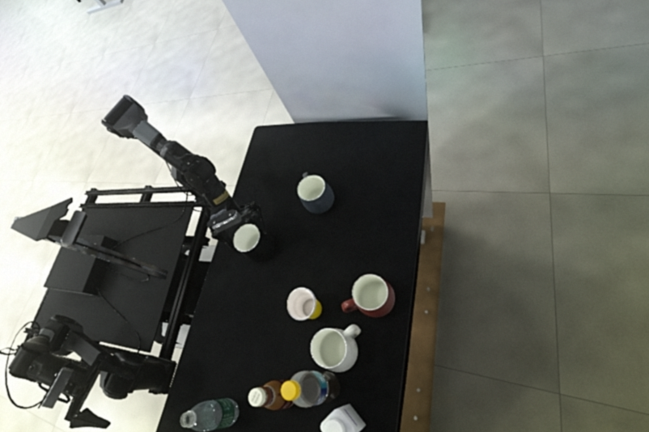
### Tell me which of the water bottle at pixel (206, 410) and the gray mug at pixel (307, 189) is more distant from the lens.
gray mug

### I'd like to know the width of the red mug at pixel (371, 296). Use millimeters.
96

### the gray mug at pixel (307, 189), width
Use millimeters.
110

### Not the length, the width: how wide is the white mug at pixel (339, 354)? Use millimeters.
109

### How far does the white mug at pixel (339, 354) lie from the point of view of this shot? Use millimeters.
787

